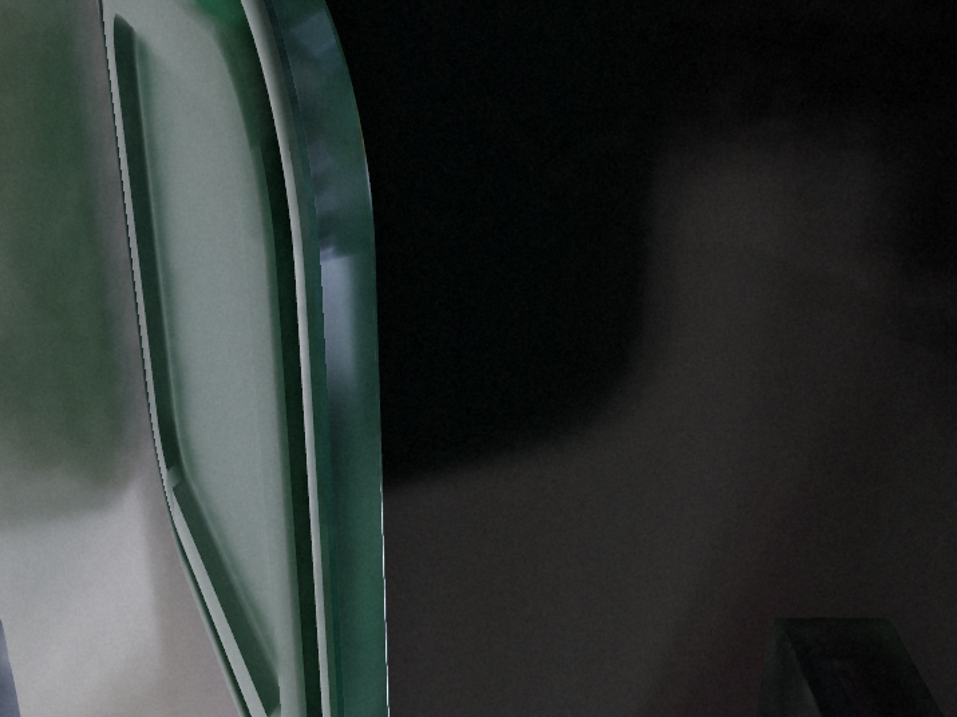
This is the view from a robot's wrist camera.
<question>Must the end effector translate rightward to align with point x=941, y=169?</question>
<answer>yes</answer>
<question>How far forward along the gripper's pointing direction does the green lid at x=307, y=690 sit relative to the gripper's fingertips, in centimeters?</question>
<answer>1.8 centimeters</answer>
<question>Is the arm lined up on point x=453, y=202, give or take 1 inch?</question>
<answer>yes</answer>
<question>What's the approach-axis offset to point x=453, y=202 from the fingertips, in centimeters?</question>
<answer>6.8 centimeters</answer>
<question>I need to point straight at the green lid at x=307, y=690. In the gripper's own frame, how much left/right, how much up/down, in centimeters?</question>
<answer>left by 0.8 centimeters and down by 1.4 centimeters</answer>
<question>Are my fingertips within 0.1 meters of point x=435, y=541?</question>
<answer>yes</answer>
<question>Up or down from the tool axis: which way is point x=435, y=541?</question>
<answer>down</answer>
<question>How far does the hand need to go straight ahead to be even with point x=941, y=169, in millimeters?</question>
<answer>50 millimeters</answer>
